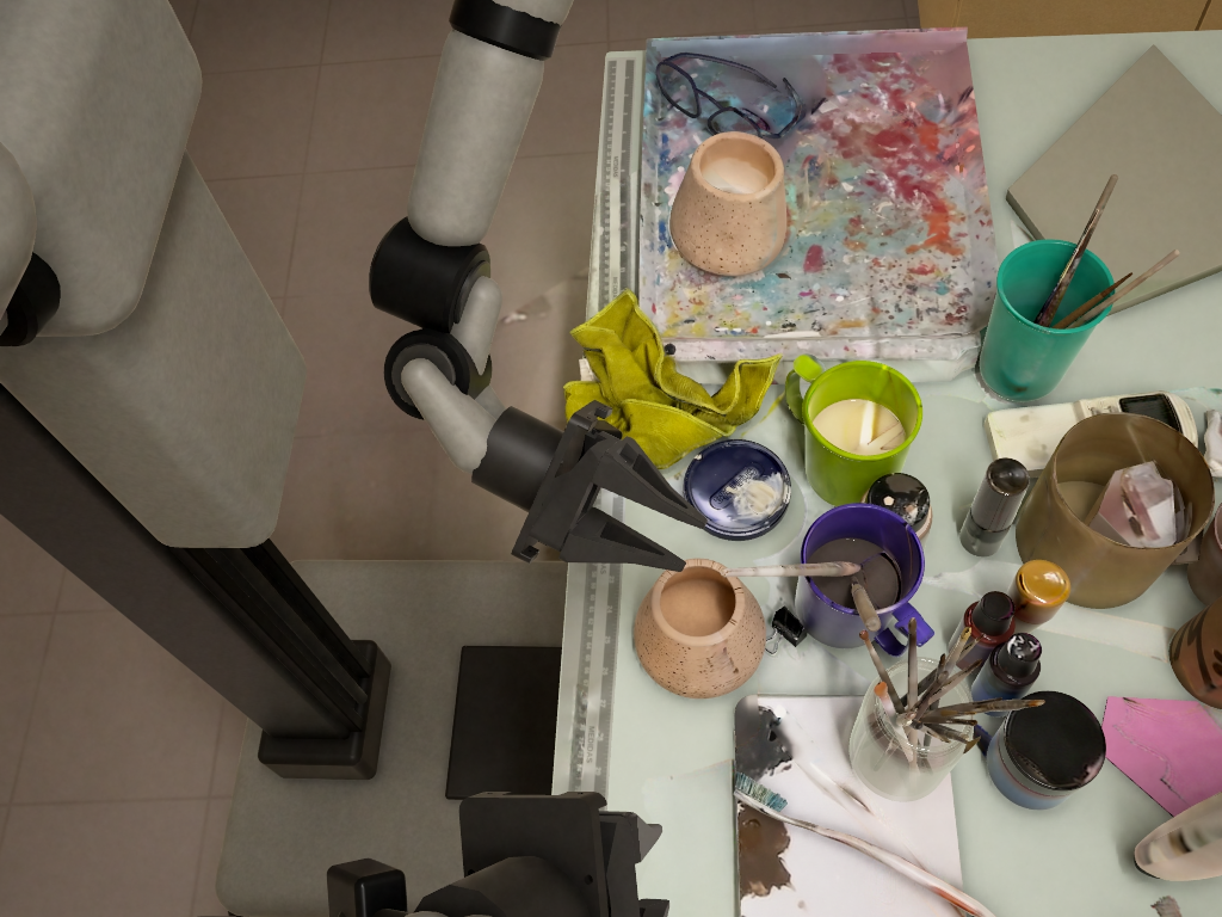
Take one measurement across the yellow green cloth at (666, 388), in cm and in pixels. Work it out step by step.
Physical size ≈ 15.6 cm
Opposite edges: (583, 353), (745, 421)
Size in the image = √((745 − 583)² + (421 − 353)²) = 176 px
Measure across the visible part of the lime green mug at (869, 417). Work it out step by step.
Physical size ≈ 9.0 cm
Opposite edges: (805, 435), (921, 403)
Size in the image = √((921 − 805)² + (435 − 403)²) = 120 px
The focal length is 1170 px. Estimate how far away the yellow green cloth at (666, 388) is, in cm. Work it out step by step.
Depth = focal length × physical size ÷ size in the image = 1170 × 15.6 ÷ 176 = 103.7 cm
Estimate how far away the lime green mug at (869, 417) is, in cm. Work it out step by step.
Depth = focal length × physical size ÷ size in the image = 1170 × 9.0 ÷ 120 = 87.8 cm
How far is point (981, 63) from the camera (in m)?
1.17
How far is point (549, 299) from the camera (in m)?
2.06
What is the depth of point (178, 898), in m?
1.61
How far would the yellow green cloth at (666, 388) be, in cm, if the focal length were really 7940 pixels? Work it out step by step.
Depth = focal length × physical size ÷ size in the image = 7940 × 15.6 ÷ 176 = 703.8 cm
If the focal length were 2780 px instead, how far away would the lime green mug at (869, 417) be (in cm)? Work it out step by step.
Depth = focal length × physical size ÷ size in the image = 2780 × 9.0 ÷ 120 = 208.5 cm
